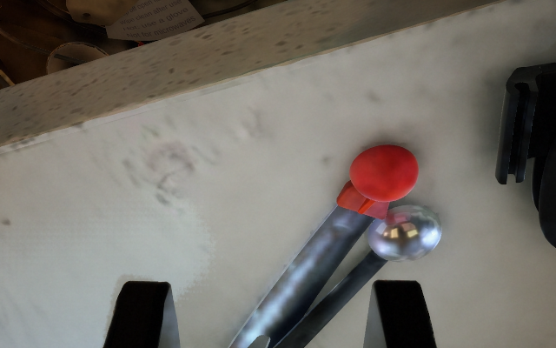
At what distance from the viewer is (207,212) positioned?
20.2cm

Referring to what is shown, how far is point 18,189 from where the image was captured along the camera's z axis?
7.69 inches

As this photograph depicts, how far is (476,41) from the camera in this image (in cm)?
16.3

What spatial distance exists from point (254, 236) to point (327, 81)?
6.1cm

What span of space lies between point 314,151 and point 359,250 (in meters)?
0.044

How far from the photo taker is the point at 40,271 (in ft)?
0.720

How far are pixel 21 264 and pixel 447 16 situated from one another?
154 millimetres

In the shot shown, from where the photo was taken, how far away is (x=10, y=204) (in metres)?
0.200

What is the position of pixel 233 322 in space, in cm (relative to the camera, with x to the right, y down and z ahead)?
(-1.6, 5.4, 23.7)

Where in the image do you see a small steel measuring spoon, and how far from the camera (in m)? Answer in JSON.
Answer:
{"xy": [397, 230], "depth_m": 0.195}

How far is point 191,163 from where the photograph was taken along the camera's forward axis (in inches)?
7.44

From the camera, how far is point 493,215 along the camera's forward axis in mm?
202

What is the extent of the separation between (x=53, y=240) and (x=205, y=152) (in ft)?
0.205

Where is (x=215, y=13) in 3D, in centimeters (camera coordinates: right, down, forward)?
(-2.9, -7.4, 30.3)

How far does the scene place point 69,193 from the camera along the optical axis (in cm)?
19.6

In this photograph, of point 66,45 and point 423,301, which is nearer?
point 423,301

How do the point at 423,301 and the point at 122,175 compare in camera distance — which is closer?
the point at 423,301

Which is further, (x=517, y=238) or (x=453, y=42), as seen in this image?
(x=517, y=238)
